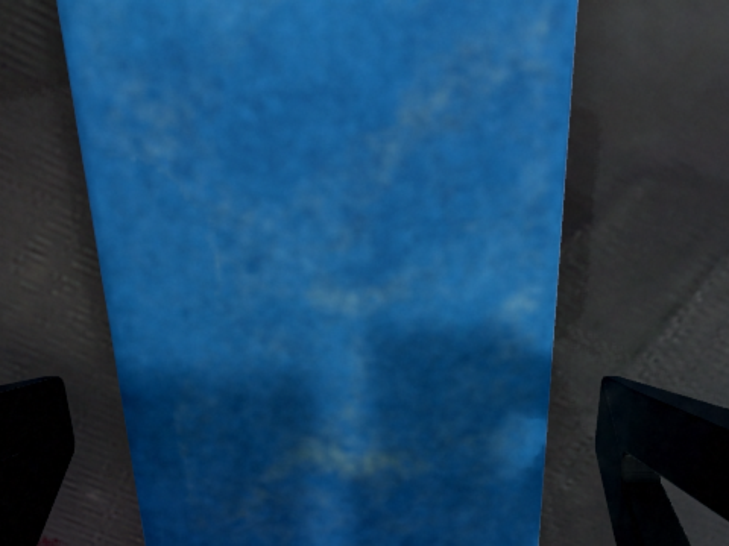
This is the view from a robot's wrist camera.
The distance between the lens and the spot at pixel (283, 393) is 12 centimetres.
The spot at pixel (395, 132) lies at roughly 11 centimetres from the camera.
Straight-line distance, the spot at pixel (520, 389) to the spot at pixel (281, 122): 6 centimetres.
